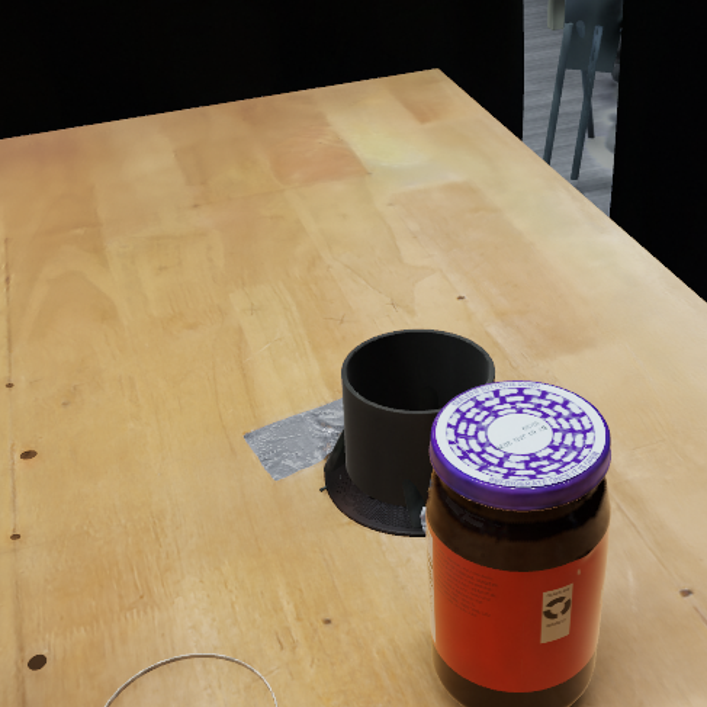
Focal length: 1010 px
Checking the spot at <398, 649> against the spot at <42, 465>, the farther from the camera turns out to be the spot at <42, 465>.
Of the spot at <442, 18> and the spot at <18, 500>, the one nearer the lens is the spot at <18, 500>.
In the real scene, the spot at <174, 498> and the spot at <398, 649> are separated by 6 in, point to point.
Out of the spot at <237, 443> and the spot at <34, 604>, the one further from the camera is the spot at <237, 443>.
